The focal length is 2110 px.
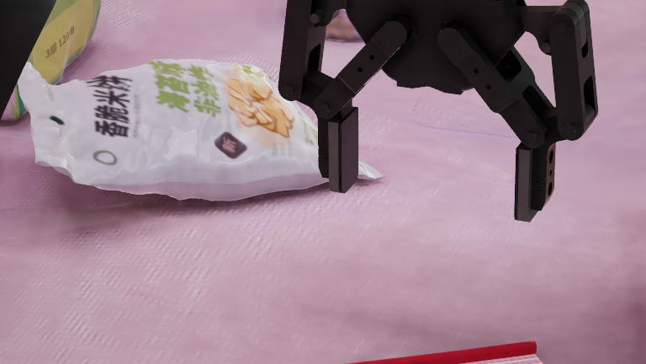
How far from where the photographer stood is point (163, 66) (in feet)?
3.808

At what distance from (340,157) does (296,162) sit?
154mm

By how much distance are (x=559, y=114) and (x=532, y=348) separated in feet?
0.402

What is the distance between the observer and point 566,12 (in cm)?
92.5

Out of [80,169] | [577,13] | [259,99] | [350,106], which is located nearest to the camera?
[577,13]

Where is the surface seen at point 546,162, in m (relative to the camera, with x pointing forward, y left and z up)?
(0.959, -0.102, 0.009)

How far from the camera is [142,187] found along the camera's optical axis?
1.105 meters

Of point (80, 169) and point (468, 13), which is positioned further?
point (80, 169)

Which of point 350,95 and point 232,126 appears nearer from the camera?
point 350,95

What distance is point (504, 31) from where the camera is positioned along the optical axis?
0.938 meters

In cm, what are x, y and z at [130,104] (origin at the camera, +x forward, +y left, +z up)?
(113.1, 10.3, 4.2)

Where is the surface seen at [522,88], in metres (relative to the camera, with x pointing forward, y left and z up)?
(0.955, -0.090, 0.042)

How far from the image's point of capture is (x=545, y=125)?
0.952 meters

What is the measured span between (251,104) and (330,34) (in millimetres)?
211

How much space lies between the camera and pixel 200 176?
1121mm

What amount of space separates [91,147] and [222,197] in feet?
0.259

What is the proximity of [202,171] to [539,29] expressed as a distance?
0.251 m

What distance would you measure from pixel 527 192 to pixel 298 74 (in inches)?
4.75

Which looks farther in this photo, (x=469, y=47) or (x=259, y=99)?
(x=259, y=99)

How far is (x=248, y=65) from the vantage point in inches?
47.42

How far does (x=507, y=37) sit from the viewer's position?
0.939m

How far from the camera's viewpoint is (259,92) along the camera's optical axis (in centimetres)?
117.3

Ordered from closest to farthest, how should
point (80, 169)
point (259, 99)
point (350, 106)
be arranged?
point (350, 106), point (80, 169), point (259, 99)
